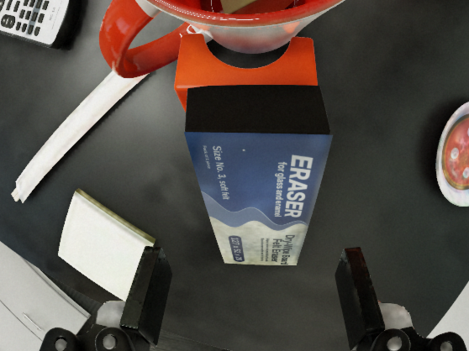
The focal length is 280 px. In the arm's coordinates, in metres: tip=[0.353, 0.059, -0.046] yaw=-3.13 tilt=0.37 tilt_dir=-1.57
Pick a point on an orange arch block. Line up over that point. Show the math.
Orange arch block: at (282, 72)
Spot straight below the gripper: (253, 224)
Offset right in the picture ≈ 0.013 m
Offset up in the picture ≈ 0.073 m
Picture right, in the arm's axes = (cos(yaw), sin(yaw)) = (cos(-3.13), sin(-3.13)) = (-1.000, -0.012)
Picture up, in the arm's axes = (-sin(yaw), cos(yaw)) = (0.012, -1.000)
Move = offset right · picture right + offset up · picture up = 0.013 · (-1.000, -0.012) + 0.073 · (0.012, -1.000) = (-0.012, -0.073) m
New position = tip + move = (0.353, 0.059) + (-0.012, -0.073) = (0.341, -0.014) m
Length of the move = √((-0.012)² + (-0.073)²) = 0.074 m
Already lined up (within 0.02 m)? 0.074 ≥ 0.02, so no
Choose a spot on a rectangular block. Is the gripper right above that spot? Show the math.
Rectangular block: at (277, 186)
Spot straight below the gripper: (253, 224)
Offset right in the picture ≈ 0.010 m
Offset up in the picture ≈ 0.027 m
Picture right, in the arm's axes = (cos(yaw), sin(yaw)) = (cos(-3.13), sin(-3.13)) = (-1.000, -0.012)
Picture up, in the arm's axes = (-sin(yaw), cos(yaw)) = (0.012, -1.000)
Move = offset right · picture right + offset up · picture up = 0.010 · (-1.000, -0.012) + 0.027 · (0.012, -1.000) = (-0.010, -0.027) m
New position = tip + move = (0.353, 0.059) + (-0.010, -0.027) = (0.343, 0.032) m
Length of the move = √((-0.010)² + (-0.027)²) = 0.029 m
Lined up (within 0.02 m)? 0.029 ≥ 0.02, so no
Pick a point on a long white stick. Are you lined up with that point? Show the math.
Long white stick: at (27, 183)
Spot straight below the gripper: (253, 224)
Offset right in the picture ≈ -0.204 m
Offset up in the picture ≈ -0.003 m
Picture right, in the arm's axes = (cos(yaw), sin(yaw)) = (cos(-3.13), sin(-3.13)) = (-1.000, -0.012)
Picture up, in the arm's axes = (-sin(yaw), cos(yaw)) = (0.012, -1.000)
Move = offset right · picture right + offset up · picture up = -0.204 · (-1.000, -0.012) + (-0.003) · (0.012, -1.000) = (0.204, 0.005) m
New position = tip + move = (0.353, 0.059) + (0.204, 0.005) = (0.557, 0.064) m
Length of the move = √(0.204² + 0.005²) = 0.204 m
Lined up (within 0.02 m)? 0.204 ≥ 0.02, so no
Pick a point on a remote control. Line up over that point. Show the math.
Remote control: at (9, 8)
Spot straight below the gripper: (253, 224)
Offset right in the picture ≈ -0.204 m
Offset up in the picture ≈ 0.150 m
Picture right, in the arm's axes = (cos(yaw), sin(yaw)) = (cos(-3.13), sin(-3.13)) = (-1.000, -0.012)
Picture up, in the arm's axes = (-sin(yaw), cos(yaw)) = (0.012, -1.000)
Move = offset right · picture right + offset up · picture up = -0.204 · (-1.000, -0.012) + 0.150 · (0.012, -1.000) = (0.206, -0.148) m
New position = tip + move = (0.353, 0.059) + (0.206, -0.148) = (0.559, -0.089) m
Length of the move = √(0.206² + (-0.148)²) = 0.254 m
Already lined up (within 0.02 m)? 0.254 ≥ 0.02, so no
